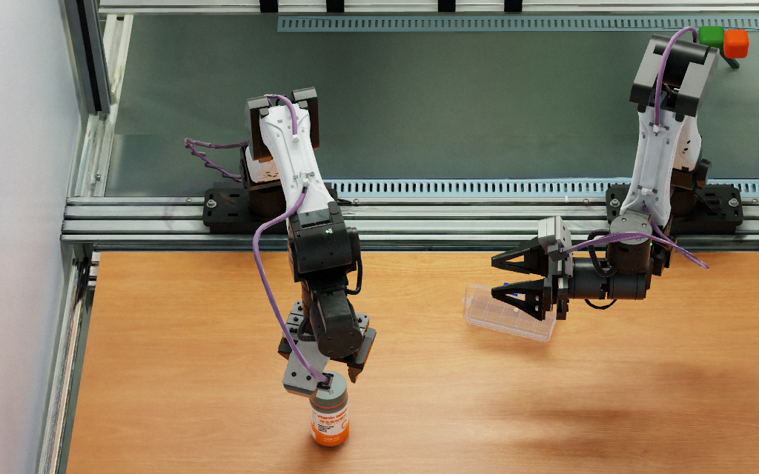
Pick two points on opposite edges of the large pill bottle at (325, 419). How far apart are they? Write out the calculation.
True size: about 5.2 cm
Opposite edges: (310, 421), (348, 418)
Size in pixels = sqrt((348 - 310)^2 + (421 - 418)^2) = 38 px
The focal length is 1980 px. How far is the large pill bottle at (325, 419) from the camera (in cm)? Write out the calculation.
Distance = focal length * true size / size in pixels = 1980 * 5.2 / 38 = 270.9 cm
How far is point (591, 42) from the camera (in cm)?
327.8
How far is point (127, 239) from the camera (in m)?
2.986
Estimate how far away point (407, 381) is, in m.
2.791
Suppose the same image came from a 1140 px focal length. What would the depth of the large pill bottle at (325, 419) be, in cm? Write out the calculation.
Distance = focal length * true size / size in pixels = 1140 * 5.2 / 38 = 156.0 cm
